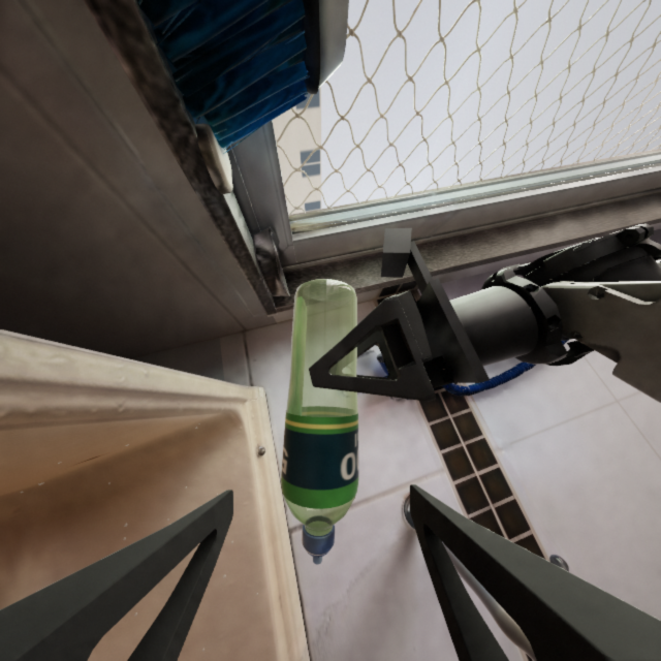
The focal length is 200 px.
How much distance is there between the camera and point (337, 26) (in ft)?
0.368

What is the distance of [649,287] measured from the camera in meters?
0.104

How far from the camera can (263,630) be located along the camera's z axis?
0.774 ft

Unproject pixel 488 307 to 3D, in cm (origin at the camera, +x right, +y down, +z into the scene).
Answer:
(10.9, -1.6, 13.9)

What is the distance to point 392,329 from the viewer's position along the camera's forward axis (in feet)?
0.431

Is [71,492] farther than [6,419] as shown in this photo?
Yes

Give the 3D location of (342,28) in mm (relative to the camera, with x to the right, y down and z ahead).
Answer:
(7, -171, 114)

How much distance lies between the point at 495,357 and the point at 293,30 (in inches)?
9.19

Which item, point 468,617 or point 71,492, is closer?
point 468,617

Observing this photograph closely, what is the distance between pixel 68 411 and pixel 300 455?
0.129 m

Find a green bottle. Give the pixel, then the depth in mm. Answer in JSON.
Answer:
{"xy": [329, 451], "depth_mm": 136}

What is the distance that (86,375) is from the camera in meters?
0.112

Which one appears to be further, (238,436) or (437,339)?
(238,436)

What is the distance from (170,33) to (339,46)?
0.089 meters

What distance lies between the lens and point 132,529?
255 millimetres

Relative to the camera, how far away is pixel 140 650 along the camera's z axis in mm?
62

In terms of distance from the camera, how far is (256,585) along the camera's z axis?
249 millimetres

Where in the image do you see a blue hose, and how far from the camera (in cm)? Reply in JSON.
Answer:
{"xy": [504, 376], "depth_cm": 39.0}

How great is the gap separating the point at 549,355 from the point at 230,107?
0.864ft
